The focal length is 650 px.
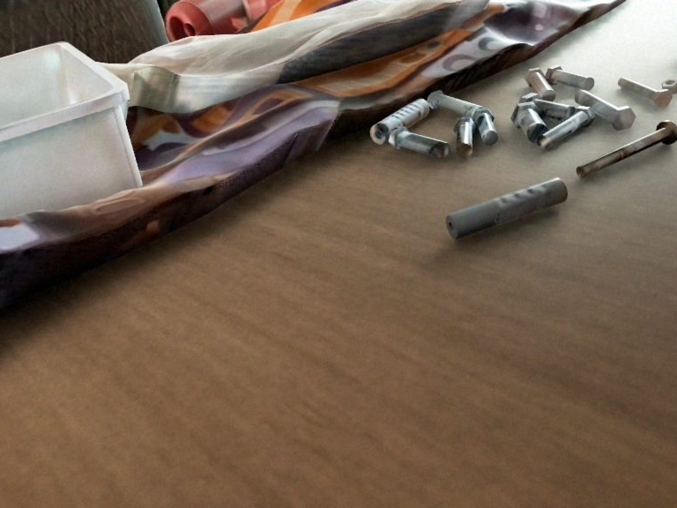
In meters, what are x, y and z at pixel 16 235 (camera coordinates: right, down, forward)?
(-0.119, -0.007, 0.242)

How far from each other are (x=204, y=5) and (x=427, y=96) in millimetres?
342

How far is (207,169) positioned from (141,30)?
0.742 meters

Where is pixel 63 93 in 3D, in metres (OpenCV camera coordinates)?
(-0.177, -0.104, 0.423)

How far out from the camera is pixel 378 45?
1.259 feet

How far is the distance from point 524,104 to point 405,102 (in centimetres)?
7.3

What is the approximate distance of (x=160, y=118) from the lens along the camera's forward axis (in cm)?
40.4

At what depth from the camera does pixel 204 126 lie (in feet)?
1.297

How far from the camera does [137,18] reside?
93.8cm

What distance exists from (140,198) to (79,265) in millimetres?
38

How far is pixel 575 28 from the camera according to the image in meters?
0.465

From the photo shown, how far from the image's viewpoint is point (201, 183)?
0.938 feet

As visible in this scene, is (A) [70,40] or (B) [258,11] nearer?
(B) [258,11]

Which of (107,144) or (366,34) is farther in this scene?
(366,34)

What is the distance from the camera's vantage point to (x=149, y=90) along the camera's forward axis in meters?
0.392

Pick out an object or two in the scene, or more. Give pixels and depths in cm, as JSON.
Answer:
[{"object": "grey cylinder", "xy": [551, 190], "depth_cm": 23.9}, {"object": "bolt", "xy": [663, 97], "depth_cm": 31.1}, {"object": "brown screw", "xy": [667, 130], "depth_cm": 27.0}]

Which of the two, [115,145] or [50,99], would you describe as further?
[50,99]

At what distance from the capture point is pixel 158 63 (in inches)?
18.53
